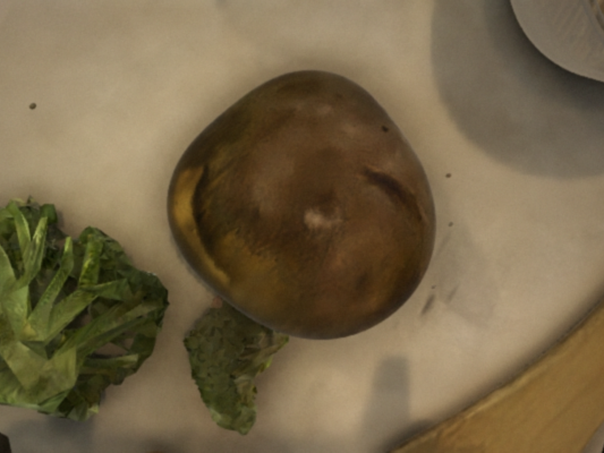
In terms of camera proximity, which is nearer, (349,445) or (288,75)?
(288,75)

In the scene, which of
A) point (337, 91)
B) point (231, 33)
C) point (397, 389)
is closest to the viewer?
point (337, 91)

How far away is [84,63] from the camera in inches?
7.20

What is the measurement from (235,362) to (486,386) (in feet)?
0.238

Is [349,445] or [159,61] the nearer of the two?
[159,61]

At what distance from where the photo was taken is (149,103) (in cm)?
18.5

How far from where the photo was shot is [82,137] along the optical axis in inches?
7.36

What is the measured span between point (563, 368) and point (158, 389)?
111 millimetres

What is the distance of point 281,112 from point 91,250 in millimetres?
55

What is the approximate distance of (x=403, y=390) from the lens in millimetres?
201

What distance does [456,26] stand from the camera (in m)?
0.180

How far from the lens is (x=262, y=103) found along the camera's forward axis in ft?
0.519

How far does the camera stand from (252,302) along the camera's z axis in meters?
0.152

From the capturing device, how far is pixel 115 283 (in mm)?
166

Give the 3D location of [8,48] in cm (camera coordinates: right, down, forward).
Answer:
(-7.5, -4.6, 18.2)

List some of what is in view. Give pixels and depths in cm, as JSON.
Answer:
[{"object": "brown mushroom", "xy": [271, 213], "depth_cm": 14.6}, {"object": "small broccoli floret", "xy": [219, 357], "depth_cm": 17.3}]

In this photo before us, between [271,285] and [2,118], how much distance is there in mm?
91

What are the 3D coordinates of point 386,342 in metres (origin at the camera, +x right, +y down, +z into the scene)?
(0.023, 0.032, 0.198)
